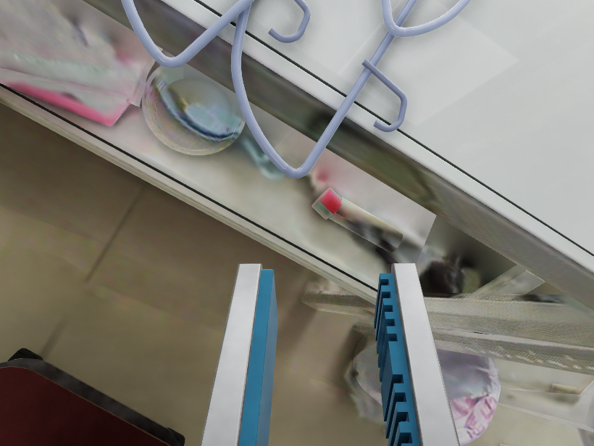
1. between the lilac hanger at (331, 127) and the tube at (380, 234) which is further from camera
the tube
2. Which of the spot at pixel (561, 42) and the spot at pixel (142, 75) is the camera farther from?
the spot at pixel (142, 75)
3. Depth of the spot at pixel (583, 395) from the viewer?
90.8 cm
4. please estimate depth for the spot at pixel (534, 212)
27.7 cm
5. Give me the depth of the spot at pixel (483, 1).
28.6 cm
